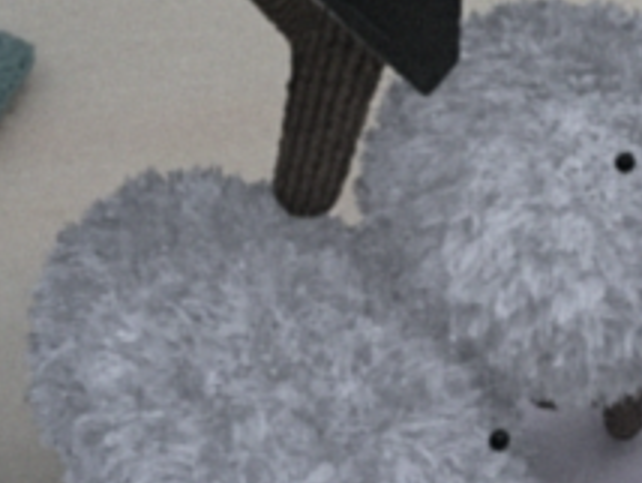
What's the range from the camera to the plush snowman at x=514, y=190 (cm)?
43.6 centimetres.
Range to the point at x=49, y=301 (cm)?
44.7 centimetres.
In this image, which is closer: the point at x=259, y=154 or the point at x=505, y=145?
The point at x=505, y=145.
